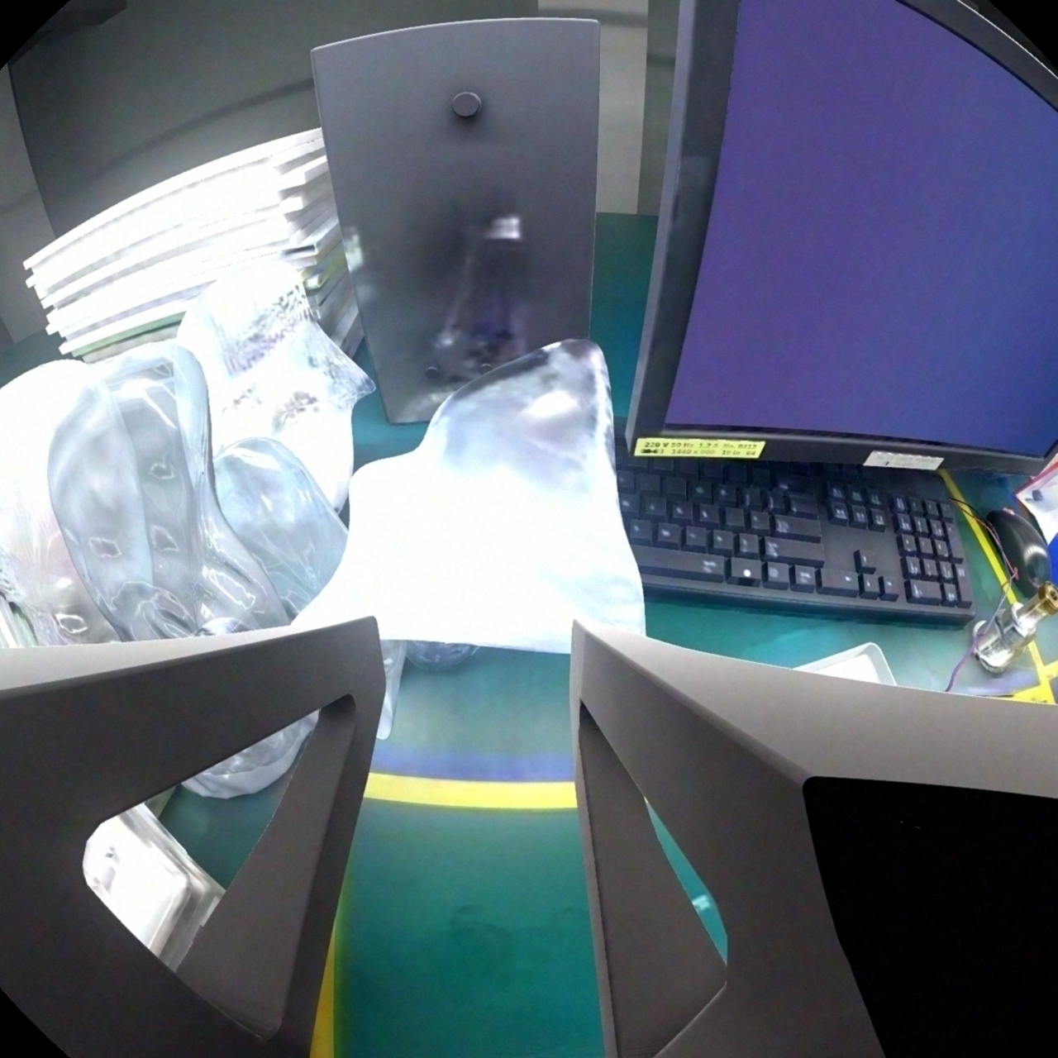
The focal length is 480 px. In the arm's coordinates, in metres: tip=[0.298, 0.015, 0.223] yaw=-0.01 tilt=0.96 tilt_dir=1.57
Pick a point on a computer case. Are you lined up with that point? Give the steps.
Computer case: at (416, 137)
Spot straight below the gripper: (519, 799)
Error right in the image ≈ -0.063 m
Error up in the image ≈ 0.315 m
Image right, in the arm's axes = (cos(yaw), sin(yaw)) = (cos(-0.01), sin(-0.01)) = (1.000, -0.010)
Image up, in the arm's axes = (-sin(yaw), cos(yaw)) = (0.010, 1.000)
Move = error right × image right + error up × image up = -0.063 × (1.000, -0.010) + 0.315 × (0.010, 1.000) = (-0.060, 0.316) m
Goal = tip + move = (0.298, 0.015) + (-0.060, 0.316) = (0.238, 0.331) m
Distance to move = √((-0.060)² + 0.316²) = 0.322 m
Lined up (within 0.02 m)? 0.322 ≥ 0.02, so no
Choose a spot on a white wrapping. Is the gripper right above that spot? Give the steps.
White wrapping: at (503, 521)
Spot straight below the gripper: (519, 799)
Error right in the image ≈ -0.002 m
Error up in the image ≈ 0.090 m
Image right, in the arm's axes = (cos(yaw), sin(yaw)) = (cos(-0.01), sin(-0.01)) = (1.000, -0.010)
Image up, in the arm's axes = (-sin(yaw), cos(yaw)) = (0.010, 1.000)
Move = error right × image right + error up × image up = -0.002 × (1.000, -0.010) + 0.090 × (0.010, 1.000) = (-0.001, 0.090) m
Goal = tip + move = (0.298, 0.015) + (-0.001, 0.090) = (0.297, 0.105) m
Distance to move = √((-0.001)² + 0.090²) = 0.090 m
Lined up (within 0.02 m)? 0.090 ≥ 0.02, so no
